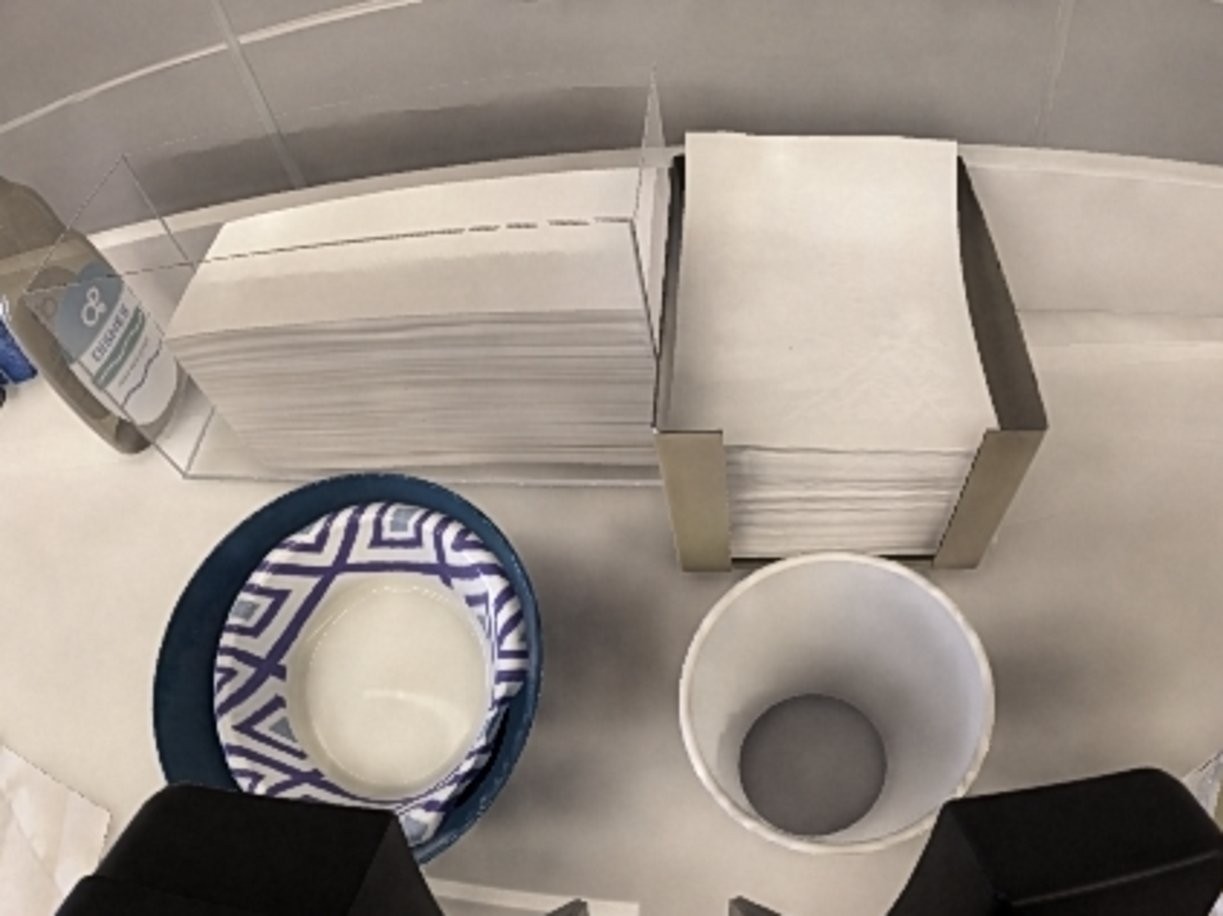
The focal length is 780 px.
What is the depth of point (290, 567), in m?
0.325
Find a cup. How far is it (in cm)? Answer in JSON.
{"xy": [857, 706], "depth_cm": 30.1}
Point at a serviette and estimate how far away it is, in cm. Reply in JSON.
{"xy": [773, 351], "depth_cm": 31.3}
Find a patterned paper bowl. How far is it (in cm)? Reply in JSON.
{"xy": [371, 666], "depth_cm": 32.7}
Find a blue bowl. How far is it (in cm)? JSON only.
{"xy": [200, 634], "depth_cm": 30.4}
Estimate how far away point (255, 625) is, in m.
0.316
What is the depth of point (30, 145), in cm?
35.8
